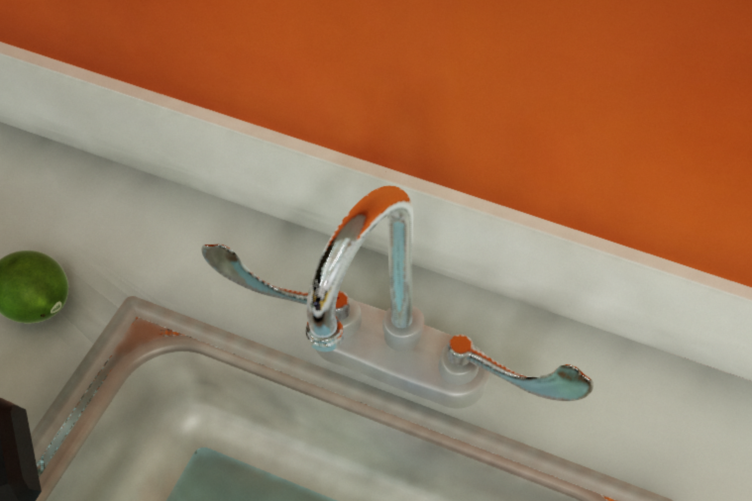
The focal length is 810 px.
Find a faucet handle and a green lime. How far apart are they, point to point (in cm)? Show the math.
Faucet handle: at (246, 278), depth: about 61.8 cm
Green lime: at (40, 294), depth: about 64.1 cm
Difference in the image plane: about 17.0 cm
Depth difference = 64.1 - 61.8 = 2.3 cm
Distance = sqrt(difference in the image plane^2 + depth difference^2) = sqrt(17.0^2 + 2.3^2) = 17.2 cm
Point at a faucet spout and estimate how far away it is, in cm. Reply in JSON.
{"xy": [397, 203], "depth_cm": 46.9}
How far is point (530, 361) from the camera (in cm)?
67.3
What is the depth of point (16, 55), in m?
0.69
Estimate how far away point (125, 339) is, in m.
0.67
